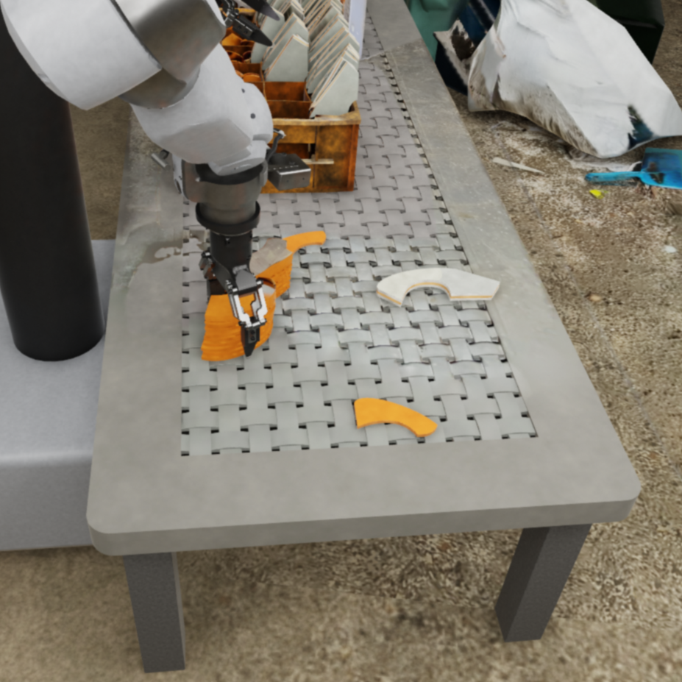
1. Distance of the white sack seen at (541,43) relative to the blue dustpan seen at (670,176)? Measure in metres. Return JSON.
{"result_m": 0.47}
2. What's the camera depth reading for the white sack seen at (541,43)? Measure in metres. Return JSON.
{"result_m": 2.06}
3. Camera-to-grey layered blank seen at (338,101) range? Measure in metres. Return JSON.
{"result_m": 1.27}
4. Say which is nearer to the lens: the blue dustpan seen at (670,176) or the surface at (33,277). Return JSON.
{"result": "surface at (33,277)"}
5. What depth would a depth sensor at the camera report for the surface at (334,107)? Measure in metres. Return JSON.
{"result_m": 1.27}
